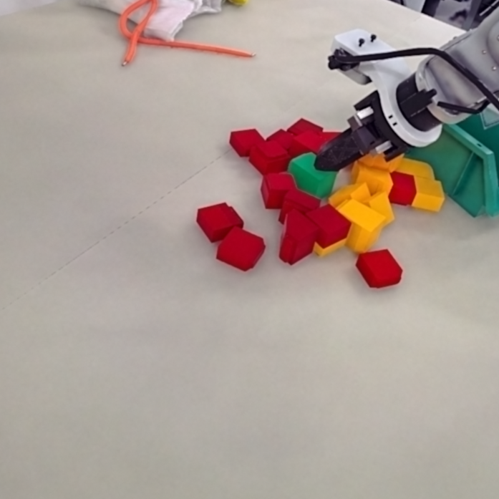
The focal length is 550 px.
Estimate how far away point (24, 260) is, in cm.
42.6
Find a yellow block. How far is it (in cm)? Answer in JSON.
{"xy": [427, 187], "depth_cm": 60.2}
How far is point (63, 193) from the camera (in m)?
0.494
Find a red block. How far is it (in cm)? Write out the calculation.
Pixel: (293, 250)
Edges: (290, 264), (304, 216)
Apparent size = sqrt((304 - 290)**2 + (264 - 216)**2) = 50 px
True size ~ 4.6 cm
Distance = focal length * true size / apparent size = 550 * 4.6 / 50 = 50.6 cm
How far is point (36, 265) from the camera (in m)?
0.425
